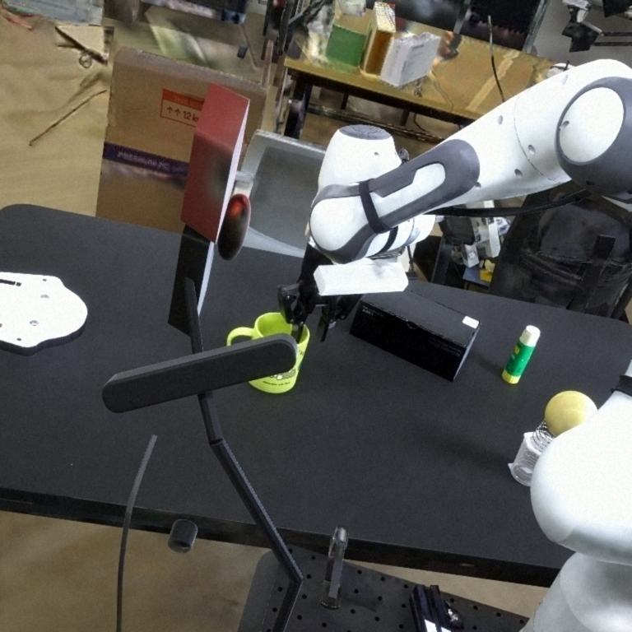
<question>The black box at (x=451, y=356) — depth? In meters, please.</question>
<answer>approx. 1.47 meters</answer>
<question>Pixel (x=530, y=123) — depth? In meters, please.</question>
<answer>approx. 0.90 meters</answer>
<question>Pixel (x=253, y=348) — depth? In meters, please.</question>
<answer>approx. 0.74 meters</answer>
